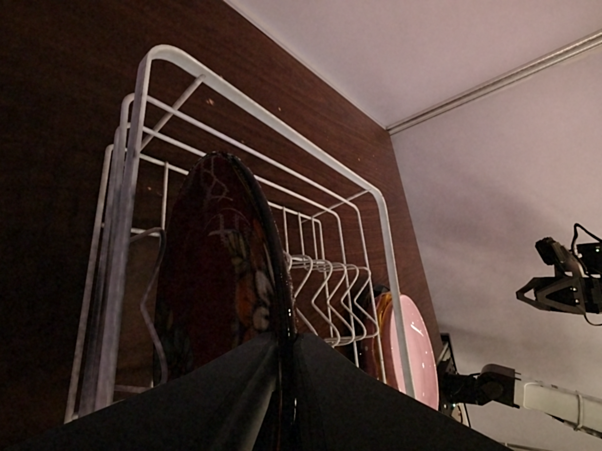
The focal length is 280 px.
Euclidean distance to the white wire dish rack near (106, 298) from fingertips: 10.5 cm
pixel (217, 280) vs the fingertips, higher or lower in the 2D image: higher
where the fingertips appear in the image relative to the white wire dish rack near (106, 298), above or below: below
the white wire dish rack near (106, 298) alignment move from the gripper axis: 8.7 cm to the left; 1.0 cm down
